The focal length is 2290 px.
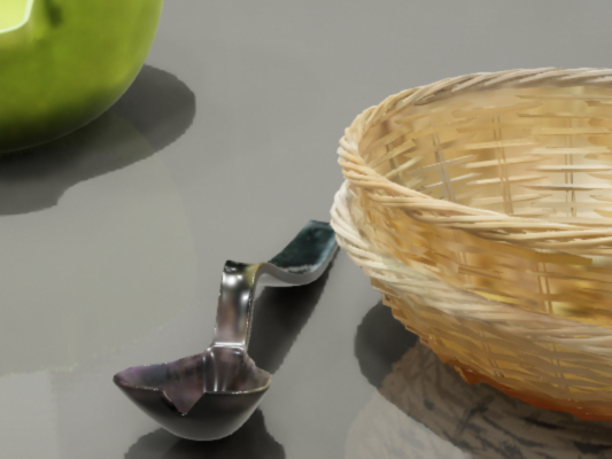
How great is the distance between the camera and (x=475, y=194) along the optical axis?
902mm

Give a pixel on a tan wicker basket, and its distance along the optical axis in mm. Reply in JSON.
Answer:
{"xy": [578, 370], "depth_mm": 748}

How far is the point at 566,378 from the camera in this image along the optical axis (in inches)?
29.79

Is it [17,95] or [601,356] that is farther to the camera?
[17,95]

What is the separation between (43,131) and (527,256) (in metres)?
0.37

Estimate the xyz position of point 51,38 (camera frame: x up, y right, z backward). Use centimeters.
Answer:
(8.4, -11.2, -100.9)

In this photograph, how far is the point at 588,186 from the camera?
0.90 meters

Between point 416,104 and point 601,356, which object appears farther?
point 416,104

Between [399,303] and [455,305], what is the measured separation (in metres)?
0.05

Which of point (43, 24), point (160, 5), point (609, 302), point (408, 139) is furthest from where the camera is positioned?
point (160, 5)

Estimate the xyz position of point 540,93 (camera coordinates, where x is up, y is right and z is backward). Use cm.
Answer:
(5.3, 9.2, -90.1)

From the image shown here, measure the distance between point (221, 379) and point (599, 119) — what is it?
19.4cm

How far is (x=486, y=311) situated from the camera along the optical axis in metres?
0.75

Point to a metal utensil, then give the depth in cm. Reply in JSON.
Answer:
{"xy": [211, 397], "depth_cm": 76.4}

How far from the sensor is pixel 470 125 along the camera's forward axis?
35.46 inches

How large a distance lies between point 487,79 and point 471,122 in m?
0.02

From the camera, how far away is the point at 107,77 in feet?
3.43

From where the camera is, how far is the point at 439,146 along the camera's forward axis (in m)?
0.90

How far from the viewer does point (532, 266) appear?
73.9cm
